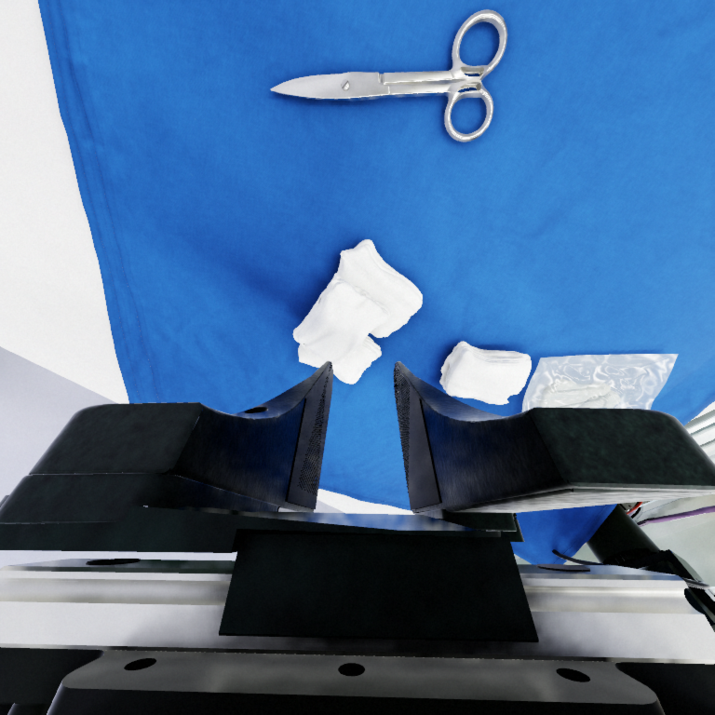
**Depth to the silver scissors at [360, 88], please. Give it in m.**
About 0.145 m.

**Work out how far the spot at pixel [46, 74] is from the camera's viewpoint. Give it in m.**
About 0.154 m.

**Please tell me the depth of the spot at pixel [492, 190] as seen from the camera. Give it in m.**
About 0.173 m.

**Estimate depth: the spot at pixel [698, 58]. Give it in m.**
About 0.139 m.

**Tell me: the spot at pixel [365, 440] or the spot at pixel [661, 9], which is nearer the camera?**
The spot at pixel [661, 9].

